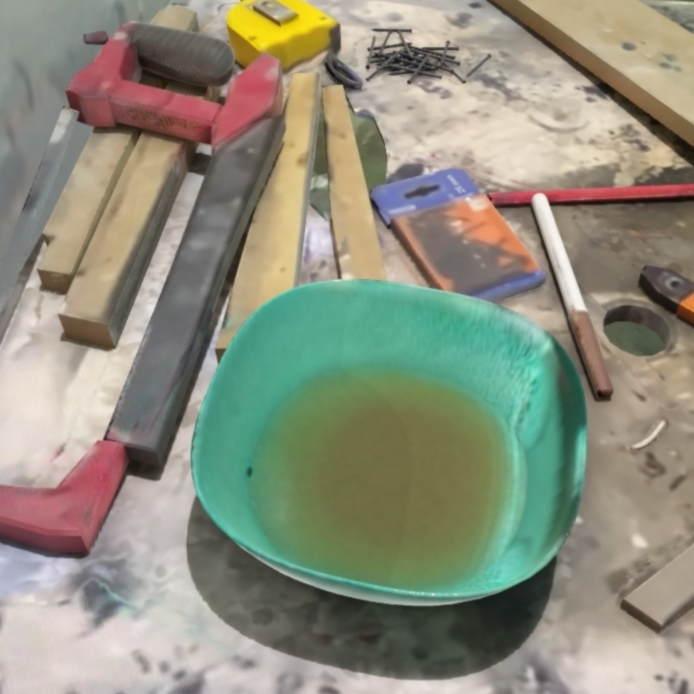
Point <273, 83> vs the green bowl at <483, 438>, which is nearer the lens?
the green bowl at <483, 438>

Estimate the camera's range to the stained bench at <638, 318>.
560 mm

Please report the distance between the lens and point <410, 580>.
417 mm

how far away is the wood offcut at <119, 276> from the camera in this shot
534 mm

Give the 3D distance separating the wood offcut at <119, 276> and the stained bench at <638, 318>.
301 mm

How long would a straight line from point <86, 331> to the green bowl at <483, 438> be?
221 mm

